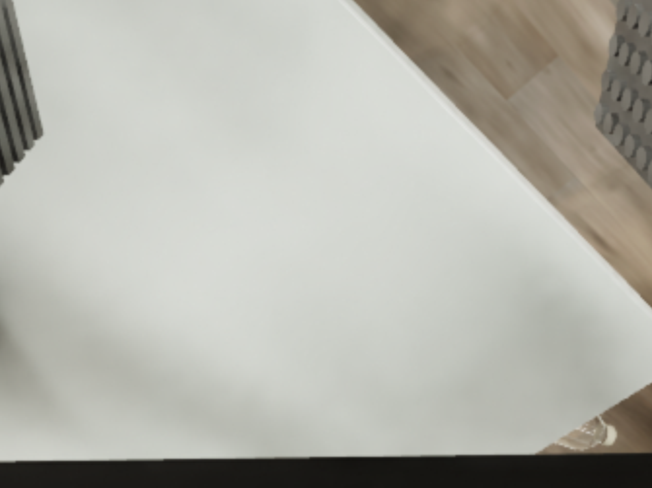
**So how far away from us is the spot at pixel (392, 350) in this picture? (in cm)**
29.3 cm.

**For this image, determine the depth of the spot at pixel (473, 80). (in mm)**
1014 mm.

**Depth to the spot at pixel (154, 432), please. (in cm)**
31.6 cm.

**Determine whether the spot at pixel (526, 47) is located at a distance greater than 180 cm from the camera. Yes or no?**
No.

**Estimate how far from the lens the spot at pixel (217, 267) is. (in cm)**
26.9 cm.

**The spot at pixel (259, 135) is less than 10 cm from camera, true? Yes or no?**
No.

